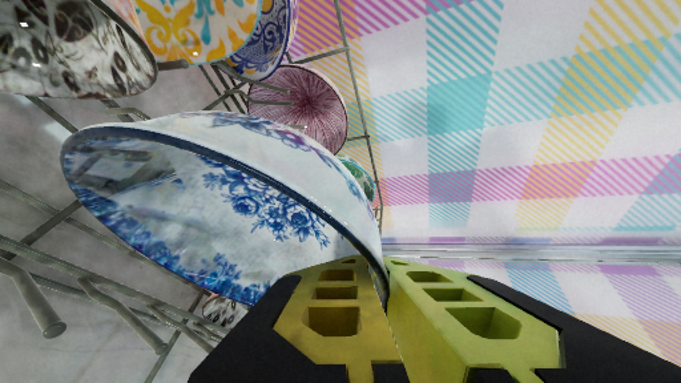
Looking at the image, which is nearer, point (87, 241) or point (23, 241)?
point (23, 241)

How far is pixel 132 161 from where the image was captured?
73mm

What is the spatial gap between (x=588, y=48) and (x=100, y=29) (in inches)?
18.28

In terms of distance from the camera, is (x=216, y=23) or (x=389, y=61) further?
(x=389, y=61)

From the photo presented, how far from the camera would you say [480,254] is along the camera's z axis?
0.52 m

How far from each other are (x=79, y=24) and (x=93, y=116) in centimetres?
9.5

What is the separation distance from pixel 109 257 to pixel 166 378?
122 mm

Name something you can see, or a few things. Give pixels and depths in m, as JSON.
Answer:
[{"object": "floral bowl", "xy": [236, 197], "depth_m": 0.123}, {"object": "wire dish rack", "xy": [56, 327], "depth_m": 0.060}]

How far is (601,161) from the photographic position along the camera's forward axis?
0.35 m

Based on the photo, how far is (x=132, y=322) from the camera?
9.6 centimetres

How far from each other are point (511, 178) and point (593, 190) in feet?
0.46

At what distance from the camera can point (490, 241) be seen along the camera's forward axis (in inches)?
20.97

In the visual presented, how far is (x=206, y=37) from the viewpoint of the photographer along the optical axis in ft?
0.48

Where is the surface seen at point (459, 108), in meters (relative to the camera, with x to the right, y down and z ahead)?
(0.194, -0.135, 0.343)

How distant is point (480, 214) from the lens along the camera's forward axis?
0.48 m

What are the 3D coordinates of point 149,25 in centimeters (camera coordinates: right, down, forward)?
(-12.6, -10.9, 13.9)

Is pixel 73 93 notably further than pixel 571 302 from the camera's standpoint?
No

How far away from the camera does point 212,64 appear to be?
20.2cm
